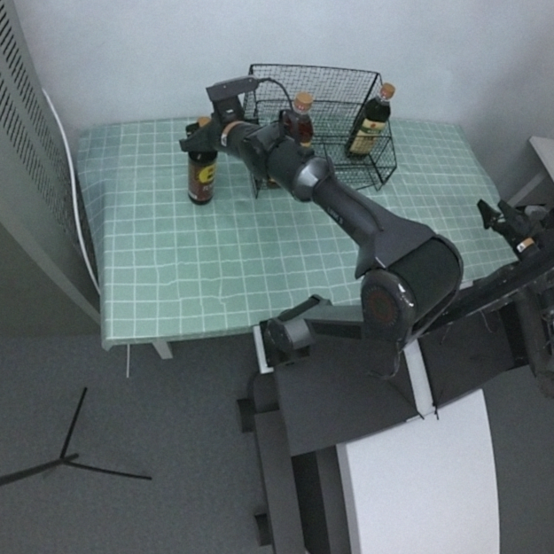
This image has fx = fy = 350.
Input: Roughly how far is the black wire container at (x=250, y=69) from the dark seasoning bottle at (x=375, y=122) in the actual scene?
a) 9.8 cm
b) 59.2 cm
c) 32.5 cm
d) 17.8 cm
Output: c
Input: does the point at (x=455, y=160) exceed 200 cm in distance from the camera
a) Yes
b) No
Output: b
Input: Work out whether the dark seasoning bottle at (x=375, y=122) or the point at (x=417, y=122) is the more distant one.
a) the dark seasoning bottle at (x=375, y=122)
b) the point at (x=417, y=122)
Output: b
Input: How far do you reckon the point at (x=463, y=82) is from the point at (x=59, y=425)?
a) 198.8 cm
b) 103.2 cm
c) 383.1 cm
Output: a
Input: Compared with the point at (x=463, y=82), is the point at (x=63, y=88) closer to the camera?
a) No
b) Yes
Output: b
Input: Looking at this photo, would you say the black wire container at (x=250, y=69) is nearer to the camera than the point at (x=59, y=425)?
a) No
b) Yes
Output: b
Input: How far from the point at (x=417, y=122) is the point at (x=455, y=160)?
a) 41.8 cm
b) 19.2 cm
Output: b
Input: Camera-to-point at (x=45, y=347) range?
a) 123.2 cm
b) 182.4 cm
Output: a
